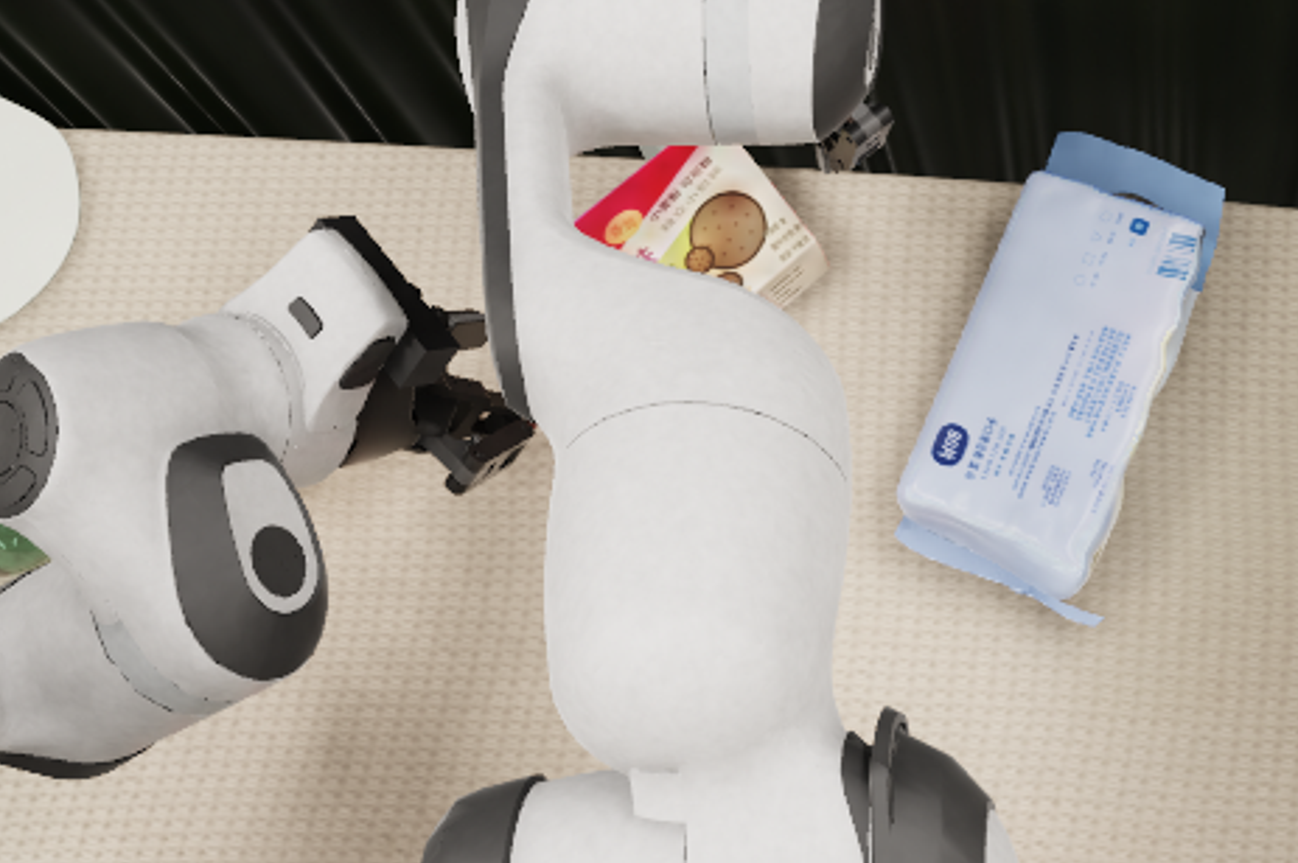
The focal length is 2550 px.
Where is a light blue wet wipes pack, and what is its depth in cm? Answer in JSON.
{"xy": [1077, 421], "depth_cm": 132.3}
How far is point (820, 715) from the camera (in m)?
0.885
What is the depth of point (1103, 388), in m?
1.326
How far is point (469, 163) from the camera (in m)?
1.488
